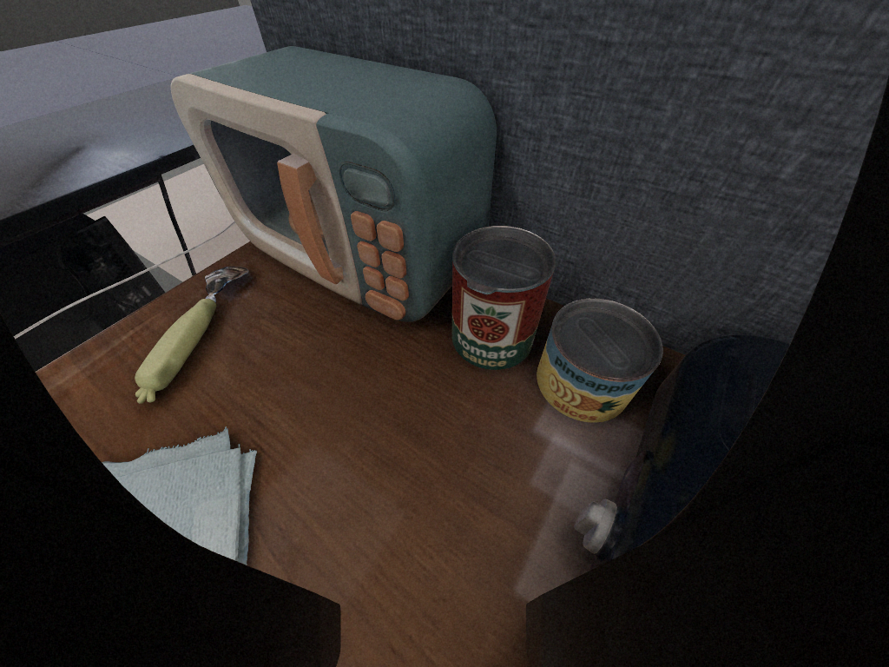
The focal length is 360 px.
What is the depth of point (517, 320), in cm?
23.1
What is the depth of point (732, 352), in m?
0.23
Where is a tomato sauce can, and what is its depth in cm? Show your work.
Position in the image: (505, 329)
Edges: (452, 312), (538, 324)
Apparent span = √((538 − 452)² + (324 − 312)²) = 87 px
True span ≈ 6.0 cm
Depth = focal length × true span ÷ apparent span = 360 × 6.0 ÷ 87 = 24.8 cm
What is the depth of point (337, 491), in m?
0.22
